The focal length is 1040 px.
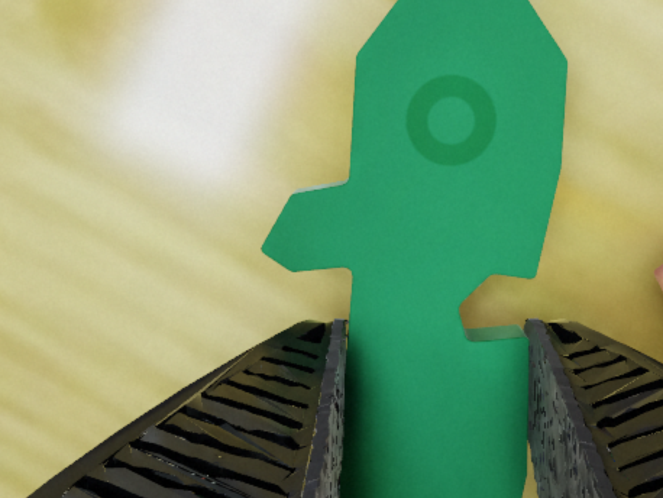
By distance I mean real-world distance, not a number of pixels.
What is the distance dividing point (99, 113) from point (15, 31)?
0.68 inches

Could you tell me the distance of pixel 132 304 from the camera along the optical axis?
0.166 metres

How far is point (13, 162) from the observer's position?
16.3 cm

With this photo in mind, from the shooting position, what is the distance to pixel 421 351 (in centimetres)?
11.9

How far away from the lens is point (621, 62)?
0.515 ft

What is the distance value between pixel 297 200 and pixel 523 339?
0.099 feet

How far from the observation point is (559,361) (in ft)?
0.349

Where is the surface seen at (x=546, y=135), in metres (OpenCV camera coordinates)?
(0.024, -0.013, 0.115)

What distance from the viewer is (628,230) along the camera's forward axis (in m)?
0.161

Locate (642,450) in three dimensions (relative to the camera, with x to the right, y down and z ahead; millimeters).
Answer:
(28, 18, 91)

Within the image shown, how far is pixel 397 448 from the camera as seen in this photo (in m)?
0.120

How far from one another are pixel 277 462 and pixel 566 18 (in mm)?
93

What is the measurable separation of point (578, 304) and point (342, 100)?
0.049m

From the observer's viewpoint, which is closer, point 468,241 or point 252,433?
point 252,433

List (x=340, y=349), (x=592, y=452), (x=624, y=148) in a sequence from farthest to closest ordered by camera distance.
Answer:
1. (x=624, y=148)
2. (x=340, y=349)
3. (x=592, y=452)

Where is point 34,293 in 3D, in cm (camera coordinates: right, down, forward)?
(-4.7, 0.7, 16.6)

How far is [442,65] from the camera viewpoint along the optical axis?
0.114 m

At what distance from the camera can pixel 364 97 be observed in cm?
11.5

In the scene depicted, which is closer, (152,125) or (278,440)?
(278,440)

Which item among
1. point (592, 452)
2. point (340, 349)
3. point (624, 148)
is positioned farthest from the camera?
point (624, 148)

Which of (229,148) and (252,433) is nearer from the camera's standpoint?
(252,433)
